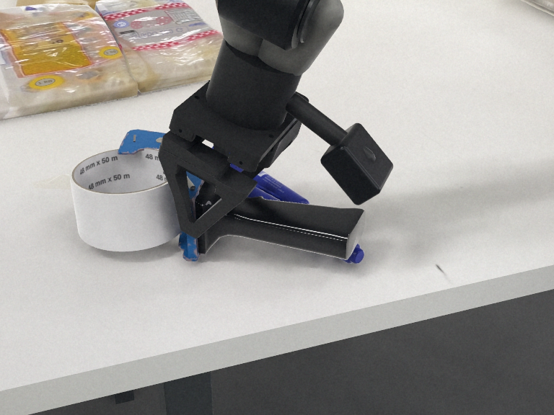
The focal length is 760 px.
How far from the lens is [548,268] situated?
584mm

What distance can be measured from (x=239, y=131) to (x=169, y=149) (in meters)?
0.05

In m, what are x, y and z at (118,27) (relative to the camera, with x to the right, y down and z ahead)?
(-0.196, -0.224, 0.947)

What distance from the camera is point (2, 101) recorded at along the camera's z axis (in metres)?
0.80

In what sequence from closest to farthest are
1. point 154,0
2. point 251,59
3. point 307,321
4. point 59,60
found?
point 251,59 → point 307,321 → point 59,60 → point 154,0

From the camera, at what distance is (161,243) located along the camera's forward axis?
0.58 meters

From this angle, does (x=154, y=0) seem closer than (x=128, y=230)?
No

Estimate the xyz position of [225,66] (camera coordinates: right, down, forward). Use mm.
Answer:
(-33, -91, 491)

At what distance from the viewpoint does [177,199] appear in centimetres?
54.0

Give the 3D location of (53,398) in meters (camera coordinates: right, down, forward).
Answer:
(-0.142, 0.121, 0.486)

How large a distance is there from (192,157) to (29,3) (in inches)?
25.35

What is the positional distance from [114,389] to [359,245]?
208 mm

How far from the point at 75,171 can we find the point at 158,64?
30.7 cm

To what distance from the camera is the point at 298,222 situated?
553 mm

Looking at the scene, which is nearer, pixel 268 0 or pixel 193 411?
pixel 268 0

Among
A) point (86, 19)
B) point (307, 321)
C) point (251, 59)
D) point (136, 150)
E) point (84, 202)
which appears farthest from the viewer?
point (86, 19)

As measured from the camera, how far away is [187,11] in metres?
0.99

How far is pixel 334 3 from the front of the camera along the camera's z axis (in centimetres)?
43.2

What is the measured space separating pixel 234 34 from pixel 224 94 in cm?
4.1

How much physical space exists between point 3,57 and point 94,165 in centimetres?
32.9

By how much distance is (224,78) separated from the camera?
1.617 feet

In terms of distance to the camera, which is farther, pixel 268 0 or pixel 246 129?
pixel 246 129

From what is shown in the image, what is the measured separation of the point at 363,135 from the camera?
516mm
